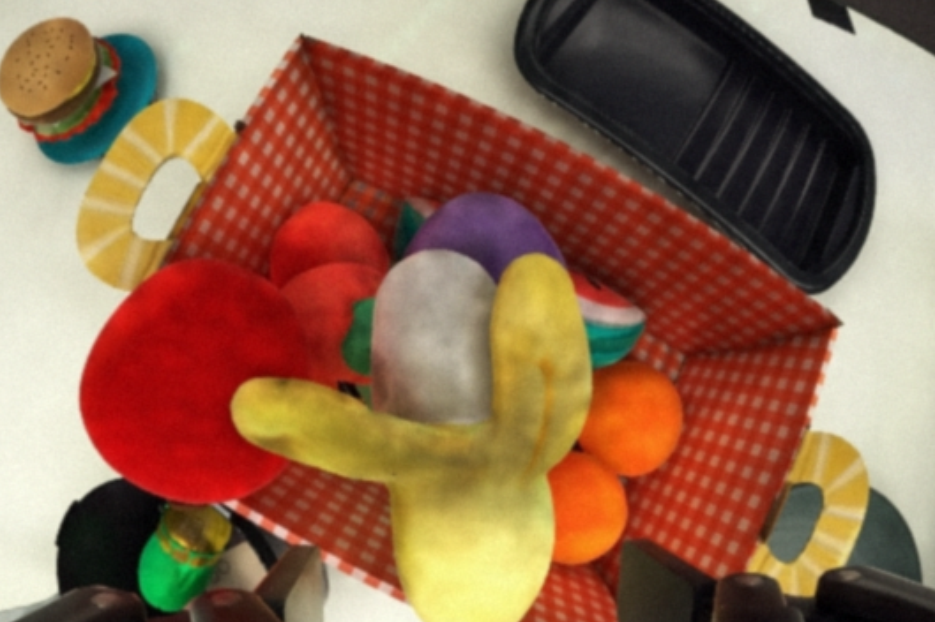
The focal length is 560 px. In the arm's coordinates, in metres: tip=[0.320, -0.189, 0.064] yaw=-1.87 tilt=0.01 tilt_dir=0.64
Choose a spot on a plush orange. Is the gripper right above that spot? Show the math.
Plush orange: at (621, 394)
Going straight down, the gripper lands at: (467, 566)
Gap right in the picture ≈ 0.080 m
Gap up in the picture ≈ 0.045 m
Picture right, in the arm's axes = (cos(yaw), sin(yaw)) = (cos(-1.87), sin(-1.87)) = (-0.295, -0.956)
Picture up, in the arm's axes = (-sin(yaw), cos(yaw)) = (0.956, -0.295)
Move = gap right · picture right + gap up · picture up = 0.080 · (-0.295, -0.956) + 0.045 · (0.956, -0.295) = (0.019, -0.090) m
Goal = tip + move = (0.320, -0.189) + (0.019, -0.090) = (0.339, -0.279) m
Length of the move = √(0.019² + (-0.090)²) = 0.092 m
Lined up (within 0.02 m)? 0.092 ≥ 0.02, so no
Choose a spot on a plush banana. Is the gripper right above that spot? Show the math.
Plush banana: at (471, 509)
Going straight down, the gripper lands at: (467, 566)
Gap right in the picture ≈ 0.000 m
Gap up in the picture ≈ 0.016 m
Picture right, in the arm's axes = (cos(yaw), sin(yaw)) = (cos(-1.87), sin(-1.87)) = (-0.295, -0.956)
Picture up, in the arm's axes = (-sin(yaw), cos(yaw)) = (0.956, -0.295)
Move = gap right · picture right + gap up · picture up = 0.000 · (-0.295, -0.956) + 0.016 · (0.956, -0.295) = (0.015, -0.005) m
Goal = tip + move = (0.320, -0.189) + (0.015, -0.005) = (0.335, -0.194) m
Length of the move = √(0.015² + (-0.005)²) = 0.016 m
Lined up (within 0.02 m)? 0.016 < 0.02, so yes
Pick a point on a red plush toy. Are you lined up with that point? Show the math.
Red plush toy: at (151, 347)
Going straight down, the gripper lands at: (467, 566)
Gap right in the picture ≈ -0.087 m
Gap up in the picture ≈ 0.057 m
Picture right, in the arm's axes = (cos(yaw), sin(yaw)) = (cos(-1.87), sin(-1.87)) = (-0.295, -0.956)
Picture up, in the arm's axes = (-sin(yaw), cos(yaw)) = (0.956, -0.295)
Move = gap right · picture right + gap up · picture up = -0.087 · (-0.295, -0.956) + 0.057 · (0.956, -0.295) = (0.080, 0.066) m
Goal = tip + move = (0.320, -0.189) + (0.080, 0.066) = (0.400, -0.123) m
Length of the move = √(0.080² + 0.066²) = 0.104 m
Lined up (within 0.02 m)? 0.104 ≥ 0.02, so no
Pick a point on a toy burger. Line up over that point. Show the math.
Toy burger: at (76, 73)
Going straight down, the gripper lands at: (467, 566)
Gap right in the picture ≈ -0.209 m
Gap up in the picture ≈ 0.225 m
Picture right, in the arm's axes = (cos(yaw), sin(yaw)) = (cos(-1.87), sin(-1.87)) = (-0.295, -0.956)
Picture up, in the arm's axes = (-sin(yaw), cos(yaw)) = (0.956, -0.295)
Move = gap right · picture right + gap up · picture up = -0.209 · (-0.295, -0.956) + 0.225 · (0.956, -0.295) = (0.277, 0.133) m
Goal = tip + move = (0.320, -0.189) + (0.277, 0.133) = (0.597, -0.056) m
Length of the move = √(0.277² + 0.133²) = 0.307 m
Lined up to begin with (within 0.02 m)? 0.307 ≥ 0.02, so no
